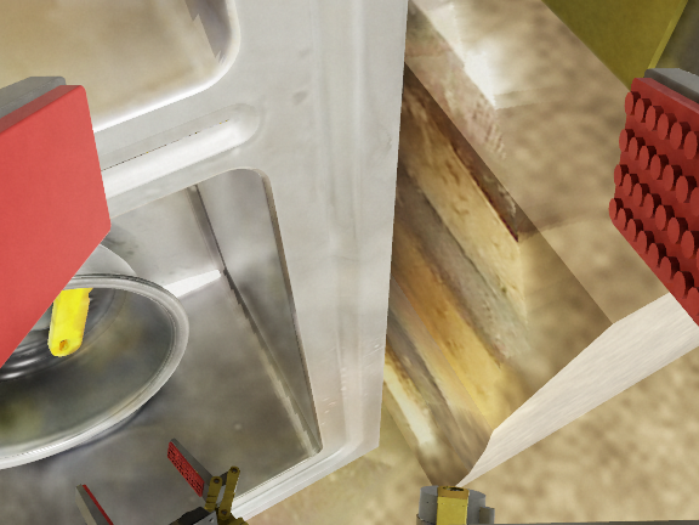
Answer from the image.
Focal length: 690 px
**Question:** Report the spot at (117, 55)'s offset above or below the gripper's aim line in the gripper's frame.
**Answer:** 0.6 in down.

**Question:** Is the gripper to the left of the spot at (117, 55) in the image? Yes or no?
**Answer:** No.

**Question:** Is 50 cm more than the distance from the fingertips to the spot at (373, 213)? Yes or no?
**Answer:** Yes.

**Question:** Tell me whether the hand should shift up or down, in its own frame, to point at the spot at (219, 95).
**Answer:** Down.

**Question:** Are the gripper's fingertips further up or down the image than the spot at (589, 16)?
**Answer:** Down.

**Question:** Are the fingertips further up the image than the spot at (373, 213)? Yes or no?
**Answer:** Yes.

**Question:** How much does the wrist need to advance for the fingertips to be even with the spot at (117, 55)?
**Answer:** Approximately 6.5 in.

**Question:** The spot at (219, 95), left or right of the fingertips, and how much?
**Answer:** 2.1 in left.

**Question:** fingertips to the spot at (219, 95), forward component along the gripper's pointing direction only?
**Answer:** Approximately 6.3 in.

